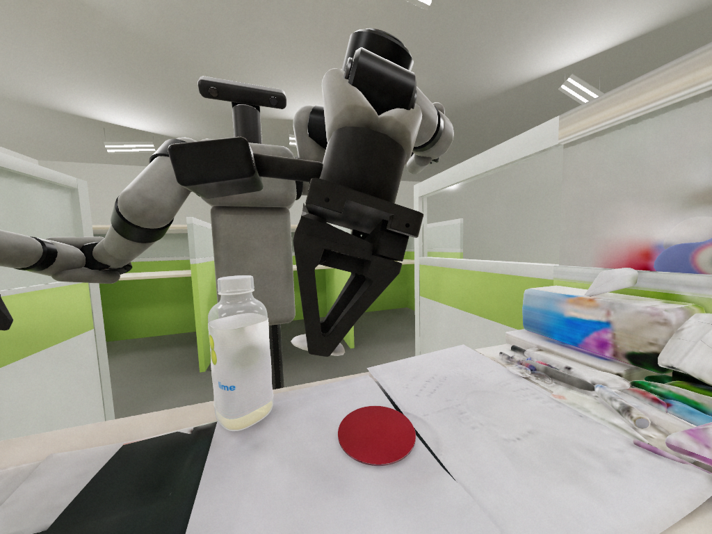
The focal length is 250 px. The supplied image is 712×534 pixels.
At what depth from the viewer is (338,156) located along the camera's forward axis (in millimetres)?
152

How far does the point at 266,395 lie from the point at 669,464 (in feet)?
1.339

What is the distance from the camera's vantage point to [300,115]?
1.776 feet

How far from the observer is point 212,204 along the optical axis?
51.5cm

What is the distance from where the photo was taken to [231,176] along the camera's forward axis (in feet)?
0.459

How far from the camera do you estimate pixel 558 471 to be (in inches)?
8.97

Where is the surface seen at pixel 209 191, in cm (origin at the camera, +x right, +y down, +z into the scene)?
(-9.2, -4.7, 15.5)

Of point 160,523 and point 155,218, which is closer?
point 160,523

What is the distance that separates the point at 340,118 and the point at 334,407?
328 mm

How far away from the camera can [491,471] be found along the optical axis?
228 mm

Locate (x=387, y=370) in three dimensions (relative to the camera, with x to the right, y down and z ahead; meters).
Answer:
(0.054, 0.178, 0.423)

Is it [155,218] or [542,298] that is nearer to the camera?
[155,218]

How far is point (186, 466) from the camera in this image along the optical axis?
244 millimetres

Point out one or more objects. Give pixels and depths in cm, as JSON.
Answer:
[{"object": "white paper", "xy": [47, 496], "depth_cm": 21.7}, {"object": "lime drink bottle", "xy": [247, 342], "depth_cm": 28.1}, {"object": "tissue pack", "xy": [615, 330], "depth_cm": 37.8}, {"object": "red round coaster", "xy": [364, 434], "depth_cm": 27.5}]

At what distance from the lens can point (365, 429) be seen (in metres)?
0.282

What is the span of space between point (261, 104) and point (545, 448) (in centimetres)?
75.8

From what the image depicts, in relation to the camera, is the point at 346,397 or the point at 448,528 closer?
the point at 448,528

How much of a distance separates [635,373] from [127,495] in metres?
0.631
